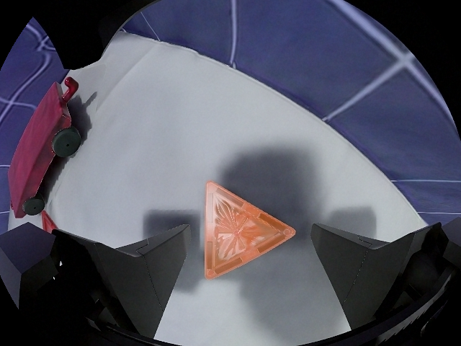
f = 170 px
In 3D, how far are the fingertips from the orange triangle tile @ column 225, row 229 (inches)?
~0.7 inches

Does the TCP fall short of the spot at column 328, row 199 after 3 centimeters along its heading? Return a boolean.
false

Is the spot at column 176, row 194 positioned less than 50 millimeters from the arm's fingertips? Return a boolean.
false

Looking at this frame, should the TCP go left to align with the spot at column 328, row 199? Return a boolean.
false

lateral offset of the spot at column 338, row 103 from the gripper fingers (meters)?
right: 0.063 meters

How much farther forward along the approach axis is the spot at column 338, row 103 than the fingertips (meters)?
~0.013 meters

